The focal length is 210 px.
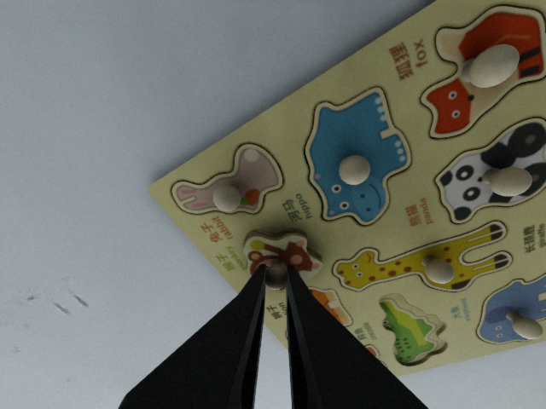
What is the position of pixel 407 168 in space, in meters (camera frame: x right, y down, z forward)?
(0.063, -0.017, 0.098)

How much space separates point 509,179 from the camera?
0.086 metres

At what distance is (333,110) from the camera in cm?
8.8

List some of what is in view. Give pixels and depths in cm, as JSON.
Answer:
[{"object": "animal puzzle board", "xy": [390, 320], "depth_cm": 14.6}]

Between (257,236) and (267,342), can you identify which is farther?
(267,342)

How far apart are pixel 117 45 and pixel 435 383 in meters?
0.317

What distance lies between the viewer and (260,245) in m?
0.109

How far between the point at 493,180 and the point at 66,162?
20.3cm

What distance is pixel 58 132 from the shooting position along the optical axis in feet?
0.334

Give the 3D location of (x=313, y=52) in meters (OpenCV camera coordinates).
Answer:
(0.016, -0.062, 0.085)

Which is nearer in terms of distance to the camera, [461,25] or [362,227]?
[461,25]

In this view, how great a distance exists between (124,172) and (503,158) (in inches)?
7.18

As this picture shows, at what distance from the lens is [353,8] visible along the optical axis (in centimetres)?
7.9

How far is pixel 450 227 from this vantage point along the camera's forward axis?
11.0 centimetres

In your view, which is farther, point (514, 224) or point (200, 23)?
point (514, 224)

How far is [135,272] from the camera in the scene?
0.139 metres

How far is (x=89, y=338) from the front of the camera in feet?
0.563

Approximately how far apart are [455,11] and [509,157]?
2.60 inches
